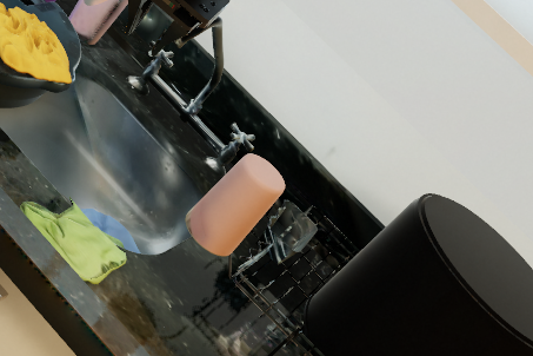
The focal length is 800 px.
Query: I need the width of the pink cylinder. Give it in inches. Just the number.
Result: 2.8
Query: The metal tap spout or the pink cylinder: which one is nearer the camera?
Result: pink cylinder
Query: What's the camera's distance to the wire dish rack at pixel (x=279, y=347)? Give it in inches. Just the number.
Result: 42.3
